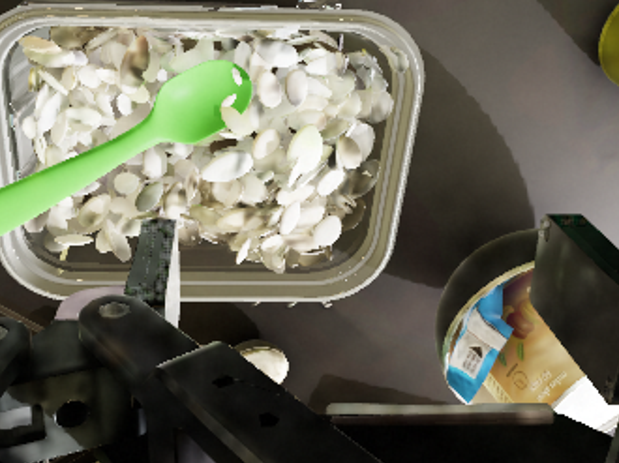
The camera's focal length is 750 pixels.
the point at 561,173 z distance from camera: 436 mm.
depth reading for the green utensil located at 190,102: 330 mm.
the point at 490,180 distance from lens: 432 mm.
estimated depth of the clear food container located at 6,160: 310 mm.
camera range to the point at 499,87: 401 mm.
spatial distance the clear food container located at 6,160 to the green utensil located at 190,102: 85 mm.
